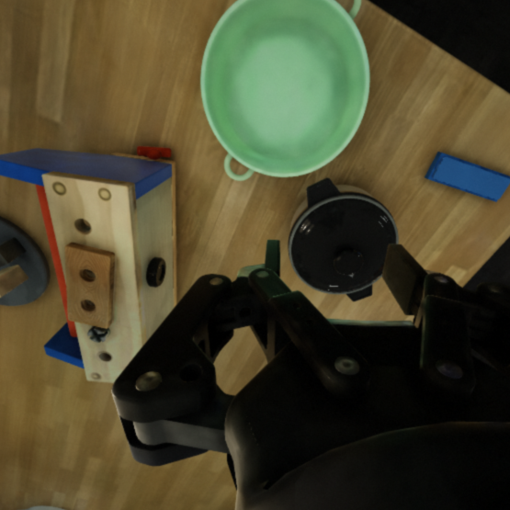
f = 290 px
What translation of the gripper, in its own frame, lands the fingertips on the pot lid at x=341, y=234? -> 3.6 cm to the right, then 4.3 cm down, then 13.8 cm forward
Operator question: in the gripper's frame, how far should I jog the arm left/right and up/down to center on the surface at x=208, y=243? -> 12.9 cm to the left, then 8.5 cm down
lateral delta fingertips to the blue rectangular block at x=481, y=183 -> 20.7 cm to the right
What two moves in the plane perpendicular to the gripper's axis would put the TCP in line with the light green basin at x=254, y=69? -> 5.8 cm to the left, then 11.7 cm up
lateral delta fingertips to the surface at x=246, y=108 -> 6.7 cm to the left
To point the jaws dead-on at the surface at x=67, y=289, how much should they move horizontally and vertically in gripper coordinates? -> 23.4 cm to the left, then 7.7 cm down
